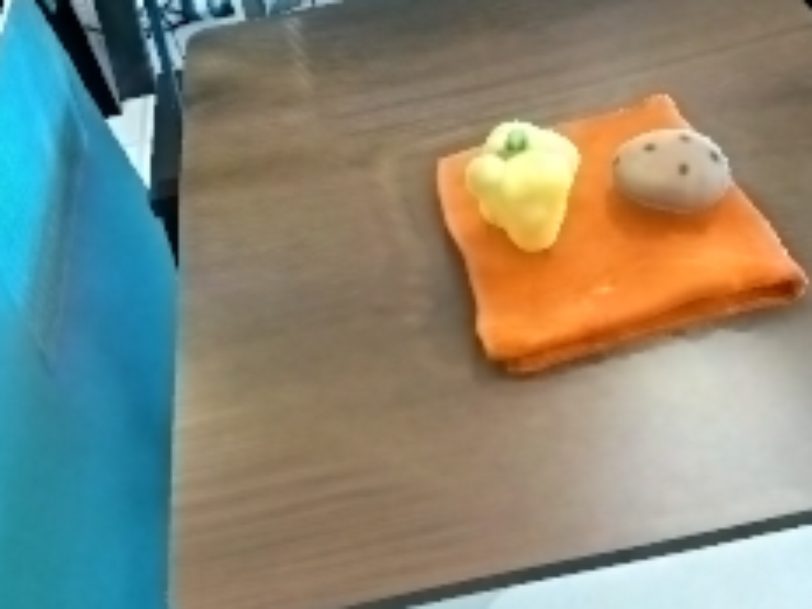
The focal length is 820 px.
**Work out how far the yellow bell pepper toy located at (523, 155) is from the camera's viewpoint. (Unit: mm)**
Looks like 377 mm.

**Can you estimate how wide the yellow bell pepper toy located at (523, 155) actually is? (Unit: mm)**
About 45 mm, judging by the image.

